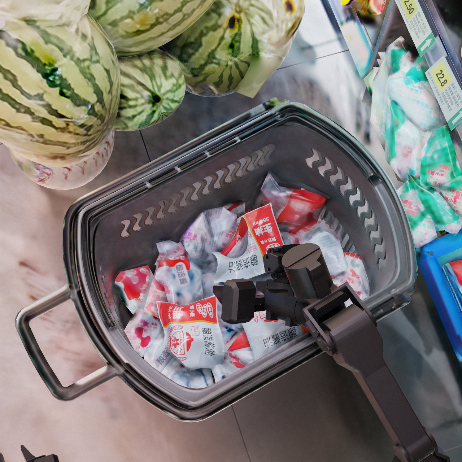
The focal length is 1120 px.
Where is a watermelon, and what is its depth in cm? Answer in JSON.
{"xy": [219, 73], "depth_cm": 196.7}
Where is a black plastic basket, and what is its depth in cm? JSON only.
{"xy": [280, 133], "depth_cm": 180.7}
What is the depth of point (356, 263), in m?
1.862
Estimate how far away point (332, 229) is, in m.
1.910
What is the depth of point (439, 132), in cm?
183.2
